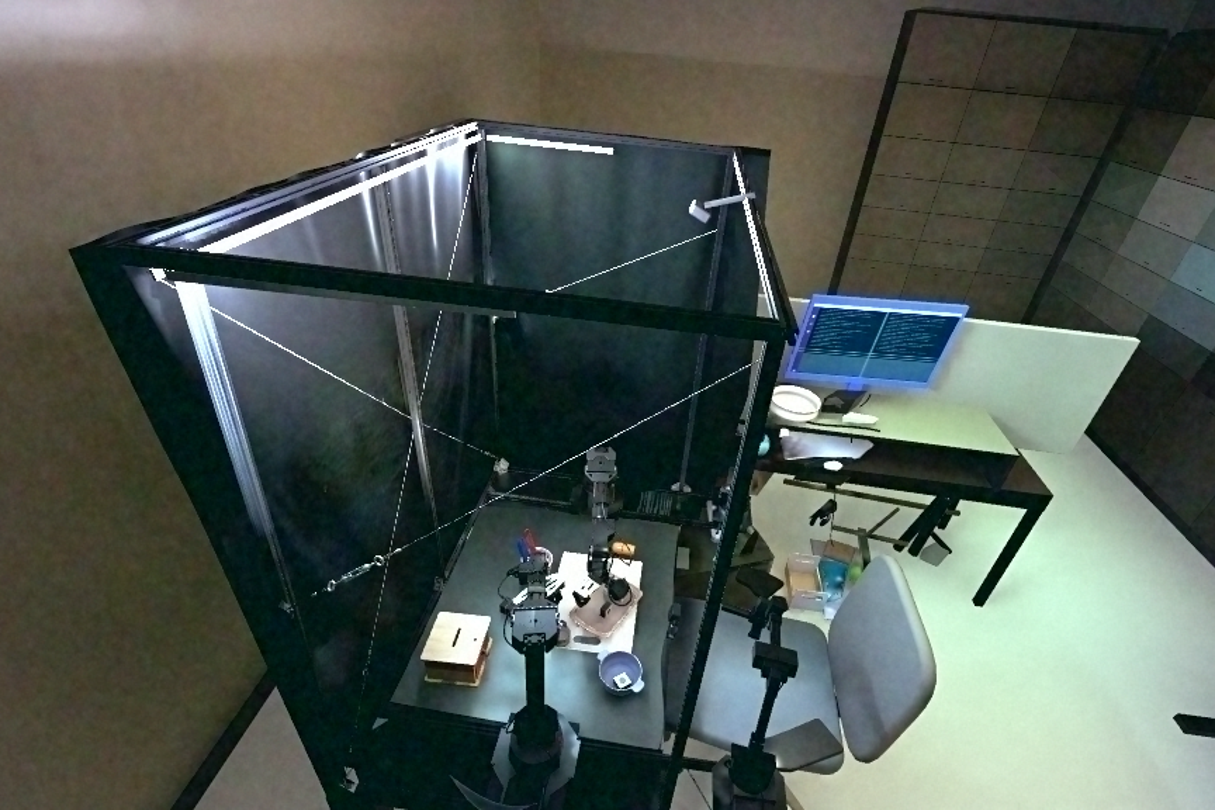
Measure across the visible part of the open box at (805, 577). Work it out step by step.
True size ≈ 27.7 cm
Edge pixels: (802, 554), (810, 610)
Apparent size = √((810 − 802)² + (610 − 554)²) = 57 px
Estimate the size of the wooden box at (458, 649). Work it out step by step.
True size ≈ 17.2 cm
Edge pixels: (424, 646), (489, 653)
Apparent size = √((489 − 424)² + (653 − 646)²) = 65 px
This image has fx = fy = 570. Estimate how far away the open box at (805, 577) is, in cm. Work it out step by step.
Distance = focal length × true size ÷ apparent size = 570 × 27.7 ÷ 57 = 277.0 cm
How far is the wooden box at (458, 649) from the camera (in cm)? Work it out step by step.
Distance = focal length × true size ÷ apparent size = 570 × 17.2 ÷ 65 = 150.8 cm
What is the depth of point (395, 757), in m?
1.405
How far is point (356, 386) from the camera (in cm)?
120.5
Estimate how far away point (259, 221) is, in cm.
89.1
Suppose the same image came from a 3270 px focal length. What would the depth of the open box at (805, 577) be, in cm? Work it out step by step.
Distance = focal length × true size ÷ apparent size = 3270 × 27.7 ÷ 57 = 1589.1 cm
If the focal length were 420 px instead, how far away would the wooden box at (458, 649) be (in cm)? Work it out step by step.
Distance = focal length × true size ÷ apparent size = 420 × 17.2 ÷ 65 = 111.1 cm
